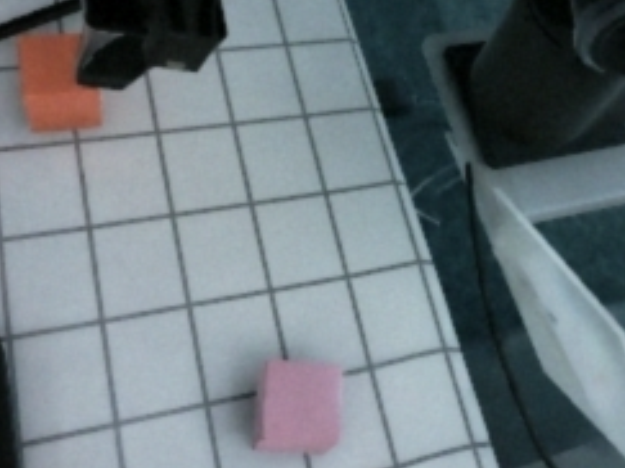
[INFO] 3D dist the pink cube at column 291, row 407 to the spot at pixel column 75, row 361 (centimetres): 10.2
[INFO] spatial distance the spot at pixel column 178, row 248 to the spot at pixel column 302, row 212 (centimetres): 6.6
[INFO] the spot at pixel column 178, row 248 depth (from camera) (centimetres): 41.0
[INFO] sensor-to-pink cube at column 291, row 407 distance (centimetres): 35.6
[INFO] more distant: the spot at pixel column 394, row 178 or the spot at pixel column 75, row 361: spot at pixel column 394, row 178
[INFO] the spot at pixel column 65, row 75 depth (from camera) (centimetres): 39.7
